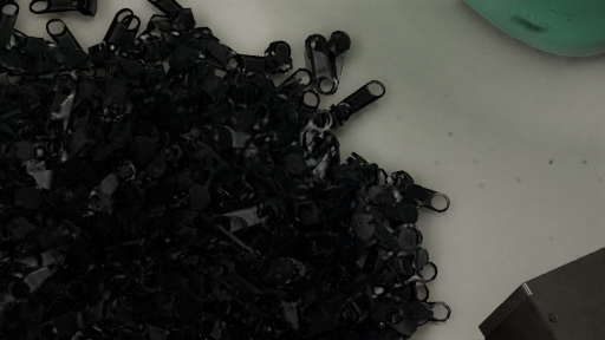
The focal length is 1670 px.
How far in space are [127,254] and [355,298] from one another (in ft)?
0.376

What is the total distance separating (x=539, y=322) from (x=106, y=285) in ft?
0.726

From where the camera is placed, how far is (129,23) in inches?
35.04

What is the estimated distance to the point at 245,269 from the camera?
819 millimetres

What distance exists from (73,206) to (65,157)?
30 mm

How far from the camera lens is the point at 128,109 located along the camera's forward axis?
2.820ft

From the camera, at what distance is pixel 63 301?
0.829 m

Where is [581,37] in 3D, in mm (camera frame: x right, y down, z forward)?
(146, -69, 872)

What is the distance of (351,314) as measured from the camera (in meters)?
0.809

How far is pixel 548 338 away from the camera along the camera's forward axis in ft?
2.292

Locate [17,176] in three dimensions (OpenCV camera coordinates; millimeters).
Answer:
(-143, 3, 837)

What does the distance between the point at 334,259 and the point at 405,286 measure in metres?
0.038

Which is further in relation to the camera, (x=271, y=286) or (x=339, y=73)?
(x=339, y=73)

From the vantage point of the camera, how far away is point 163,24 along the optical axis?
2.910 feet

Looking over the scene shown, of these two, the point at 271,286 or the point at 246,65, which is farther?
the point at 246,65

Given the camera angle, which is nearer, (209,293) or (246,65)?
(209,293)

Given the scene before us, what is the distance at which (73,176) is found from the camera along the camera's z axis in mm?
838

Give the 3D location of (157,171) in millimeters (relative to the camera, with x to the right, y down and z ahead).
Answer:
(-73, 1, 836)

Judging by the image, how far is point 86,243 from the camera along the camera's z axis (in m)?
0.816

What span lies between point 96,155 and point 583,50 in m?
0.263

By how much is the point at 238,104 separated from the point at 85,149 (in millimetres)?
82
